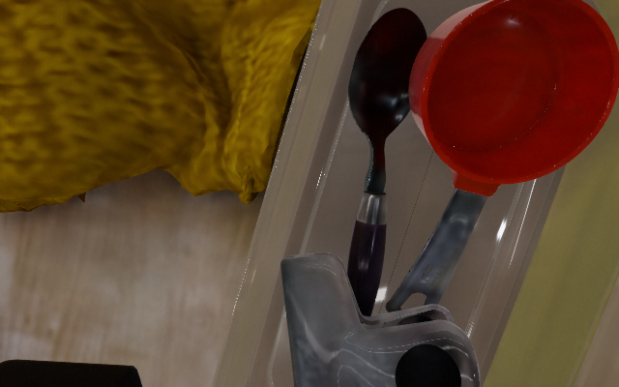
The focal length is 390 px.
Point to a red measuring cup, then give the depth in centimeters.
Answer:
[469, 103], 15.9 centimeters

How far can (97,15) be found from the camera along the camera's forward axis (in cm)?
11.7

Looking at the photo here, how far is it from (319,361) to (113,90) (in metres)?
0.12

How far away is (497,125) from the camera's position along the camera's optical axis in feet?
0.53

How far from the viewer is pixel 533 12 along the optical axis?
13.9cm

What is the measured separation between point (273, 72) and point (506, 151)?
9.9 centimetres

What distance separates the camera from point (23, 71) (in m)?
0.11

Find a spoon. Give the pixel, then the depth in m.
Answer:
(373, 99), 0.165 m

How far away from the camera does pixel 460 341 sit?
0.13m

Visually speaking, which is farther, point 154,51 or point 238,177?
point 238,177

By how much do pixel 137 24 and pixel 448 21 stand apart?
107 millimetres

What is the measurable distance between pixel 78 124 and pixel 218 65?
58 millimetres

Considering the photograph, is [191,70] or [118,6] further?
[191,70]

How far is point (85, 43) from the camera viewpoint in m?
0.12

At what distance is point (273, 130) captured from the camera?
0.14m

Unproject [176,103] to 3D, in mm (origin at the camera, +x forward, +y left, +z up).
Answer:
(138, 47, 32)

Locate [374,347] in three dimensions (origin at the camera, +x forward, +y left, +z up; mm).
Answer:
(141, -24, -56)

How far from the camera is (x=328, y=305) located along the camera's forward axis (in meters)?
0.15
